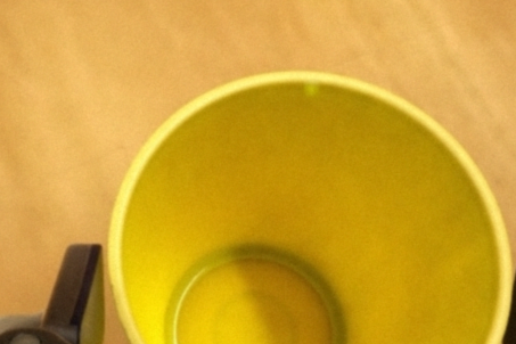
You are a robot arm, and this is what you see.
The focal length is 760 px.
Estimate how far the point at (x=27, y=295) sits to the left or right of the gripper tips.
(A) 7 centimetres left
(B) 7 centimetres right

A

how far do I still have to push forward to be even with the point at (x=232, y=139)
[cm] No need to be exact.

1 centimetre

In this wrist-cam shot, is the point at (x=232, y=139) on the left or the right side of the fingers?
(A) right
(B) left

B

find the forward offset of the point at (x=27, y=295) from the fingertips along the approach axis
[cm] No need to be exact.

5 centimetres

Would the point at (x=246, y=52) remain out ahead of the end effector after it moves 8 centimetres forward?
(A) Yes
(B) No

A

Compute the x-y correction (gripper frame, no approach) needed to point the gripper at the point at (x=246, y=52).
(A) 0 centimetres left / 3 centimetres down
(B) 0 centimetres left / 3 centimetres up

B

